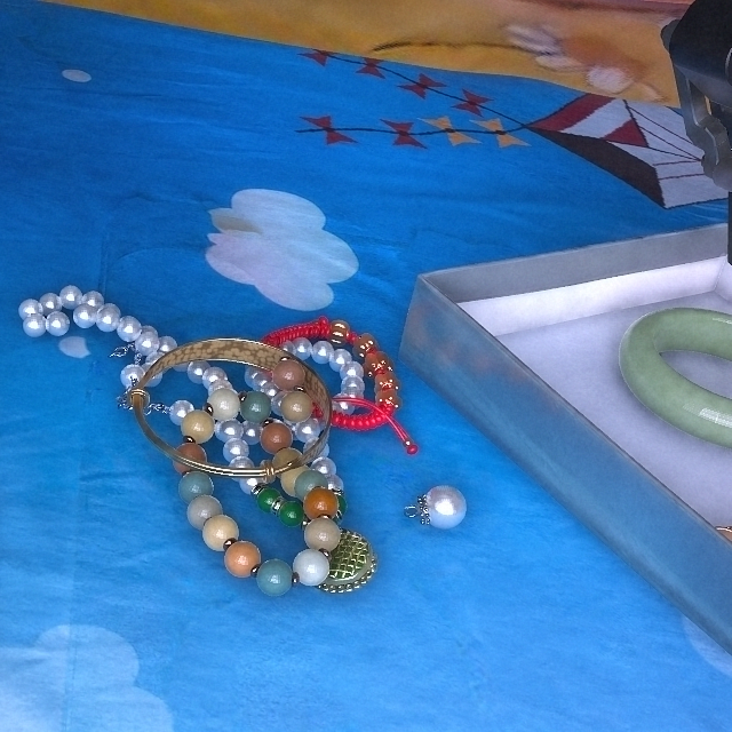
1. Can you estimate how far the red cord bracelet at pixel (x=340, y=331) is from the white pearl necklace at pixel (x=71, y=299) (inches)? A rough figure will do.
roughly 4 inches
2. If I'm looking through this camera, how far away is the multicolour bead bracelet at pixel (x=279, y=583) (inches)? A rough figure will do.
roughly 18 inches
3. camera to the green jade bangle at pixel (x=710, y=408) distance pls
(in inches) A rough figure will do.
roughly 23 inches
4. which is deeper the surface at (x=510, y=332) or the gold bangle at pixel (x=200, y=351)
the surface at (x=510, y=332)
